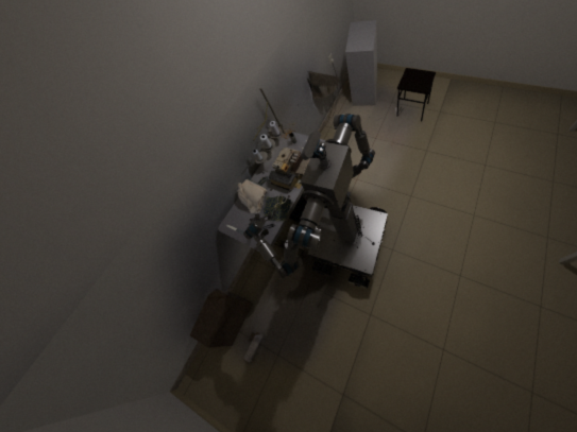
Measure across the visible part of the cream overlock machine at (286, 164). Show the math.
Physical span ≈ 34.7 cm
Edge pixels: (280, 187), (292, 148)
Span in the image = √((292 - 280)² + (187 - 148)²) = 41 px
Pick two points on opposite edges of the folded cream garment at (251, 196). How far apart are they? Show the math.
Physical span ≈ 23.0 cm
Edge pixels: (237, 190), (263, 202)
Span in the image = √((263 - 237)² + (202 - 190)²) = 29 px
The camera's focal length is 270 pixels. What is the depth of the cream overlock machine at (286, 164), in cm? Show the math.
Distance from the camera = focal length × physical span / span in the image = 270 × 34.7 / 41 = 228.5 cm
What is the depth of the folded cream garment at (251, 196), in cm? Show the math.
Distance from the camera = focal length × physical span / span in the image = 270 × 23.0 / 29 = 214.1 cm
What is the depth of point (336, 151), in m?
1.433
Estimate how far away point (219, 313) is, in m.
2.185
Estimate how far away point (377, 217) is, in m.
2.425
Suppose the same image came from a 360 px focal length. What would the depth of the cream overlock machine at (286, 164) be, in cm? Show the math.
Distance from the camera = focal length × physical span / span in the image = 360 × 34.7 / 41 = 304.7 cm
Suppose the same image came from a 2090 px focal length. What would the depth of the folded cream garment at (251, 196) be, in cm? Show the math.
Distance from the camera = focal length × physical span / span in the image = 2090 × 23.0 / 29 = 1657.6 cm
